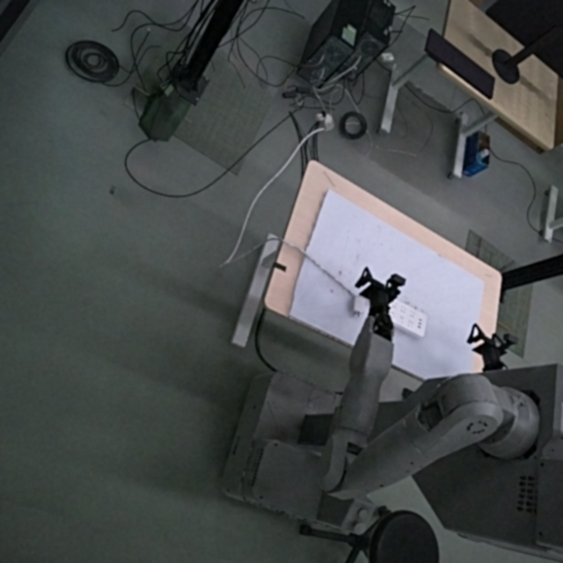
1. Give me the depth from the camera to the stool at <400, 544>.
In this image, the depth of the stool at <400, 544> is roughly 6.2 feet.
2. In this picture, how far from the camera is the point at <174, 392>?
Relative to the camera, the point at <174, 392> sits at a depth of 6.8 feet.
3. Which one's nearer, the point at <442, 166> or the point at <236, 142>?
Between the point at <442, 166> and the point at <236, 142>, the one more in the foreground is the point at <236, 142>.
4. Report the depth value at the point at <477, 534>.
Seen from the camera, the point at <477, 534> lies at a depth of 3.7 feet.
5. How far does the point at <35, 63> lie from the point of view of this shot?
The depth of the point at <35, 63> is 7.0 feet.
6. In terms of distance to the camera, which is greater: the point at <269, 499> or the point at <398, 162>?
As for the point at <269, 499> and the point at <398, 162>, the farther away is the point at <398, 162>.
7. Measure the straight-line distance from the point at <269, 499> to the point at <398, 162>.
distance from the point at <269, 499> to the point at <398, 162> is roughly 6.8 feet
